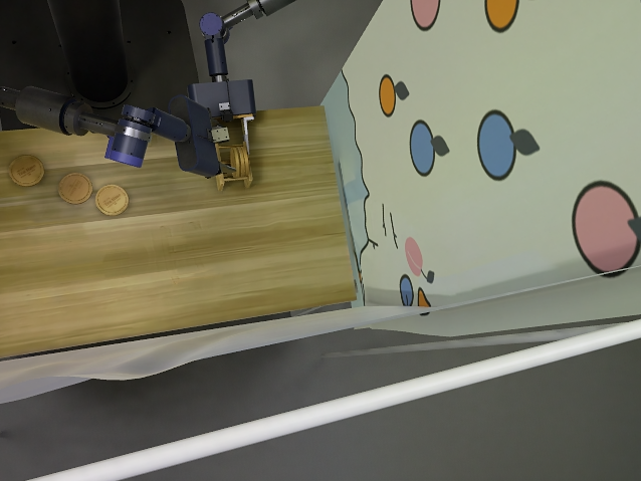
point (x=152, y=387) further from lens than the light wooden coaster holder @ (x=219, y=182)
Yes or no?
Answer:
Yes.
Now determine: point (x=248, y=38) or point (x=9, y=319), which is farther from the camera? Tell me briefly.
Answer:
Point (x=248, y=38) lies farther out.
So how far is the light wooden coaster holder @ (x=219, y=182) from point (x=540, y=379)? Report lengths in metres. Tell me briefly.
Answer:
They're about 1.63 m apart.
